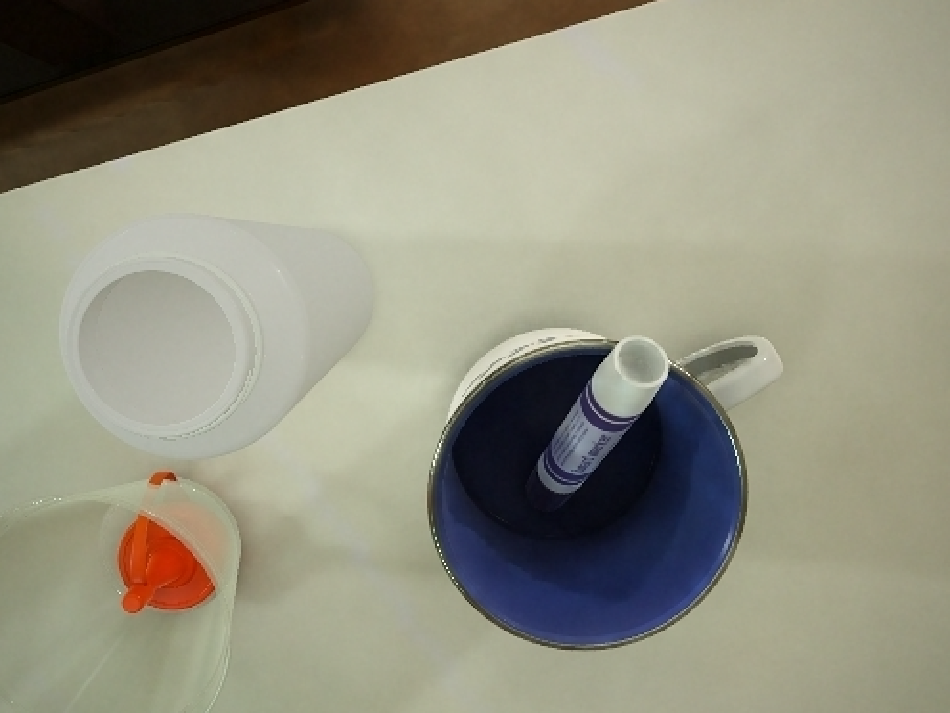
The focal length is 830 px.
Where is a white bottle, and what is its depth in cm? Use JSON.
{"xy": [272, 317], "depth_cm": 17.4}
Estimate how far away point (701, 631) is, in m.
0.352
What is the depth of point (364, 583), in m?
0.345
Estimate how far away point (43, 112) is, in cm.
99.4
